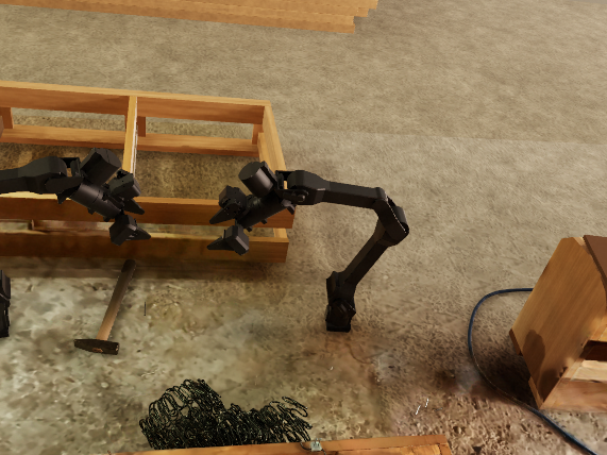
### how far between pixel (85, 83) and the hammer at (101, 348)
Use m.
roughly 1.36m

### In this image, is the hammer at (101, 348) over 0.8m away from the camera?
yes

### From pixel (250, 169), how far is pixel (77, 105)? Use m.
roughly 0.96m

